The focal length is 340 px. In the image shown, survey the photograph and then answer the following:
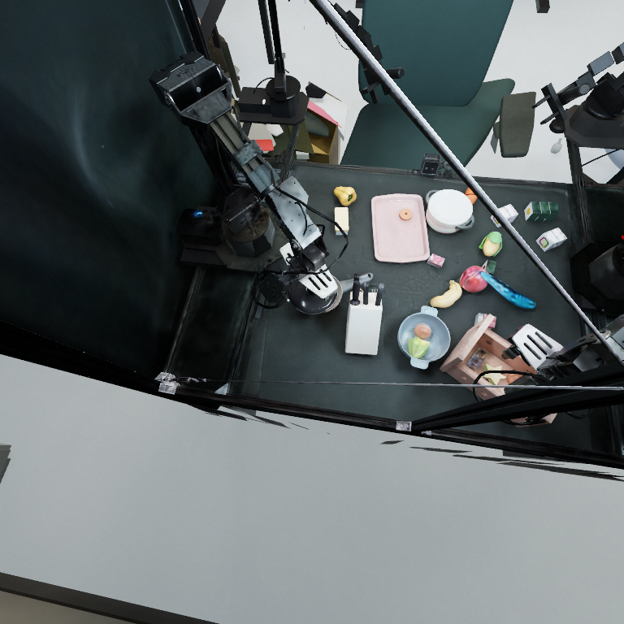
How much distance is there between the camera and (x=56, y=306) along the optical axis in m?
0.516

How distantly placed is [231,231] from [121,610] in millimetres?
1460

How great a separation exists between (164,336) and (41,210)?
468 millimetres

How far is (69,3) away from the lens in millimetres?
491

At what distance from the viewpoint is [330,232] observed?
98.1cm

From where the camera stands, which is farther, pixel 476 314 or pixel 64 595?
pixel 64 595

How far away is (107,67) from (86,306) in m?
0.425

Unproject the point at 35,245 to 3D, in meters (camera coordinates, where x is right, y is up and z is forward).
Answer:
(-0.377, 0.090, 0.464)

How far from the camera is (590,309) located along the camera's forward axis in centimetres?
82.7

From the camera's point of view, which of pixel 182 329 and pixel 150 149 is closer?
pixel 150 149

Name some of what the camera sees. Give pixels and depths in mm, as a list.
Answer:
- pink rectangular slab (395,236): 960 mm
- white round container (452,204): 932 mm
- blue bowl (441,334): 829 mm
- long blue toy (515,296): 840 mm
- white box (357,318): 764 mm

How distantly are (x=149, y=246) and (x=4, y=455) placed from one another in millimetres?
1442

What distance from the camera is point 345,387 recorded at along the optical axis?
2.693ft

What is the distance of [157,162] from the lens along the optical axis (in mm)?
798

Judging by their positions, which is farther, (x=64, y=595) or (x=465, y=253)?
(x=64, y=595)

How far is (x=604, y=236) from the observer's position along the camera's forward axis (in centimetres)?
92.7

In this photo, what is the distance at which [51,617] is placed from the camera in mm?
1169

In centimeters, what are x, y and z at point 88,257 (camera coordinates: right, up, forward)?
(-36.6, 8.9, 55.8)
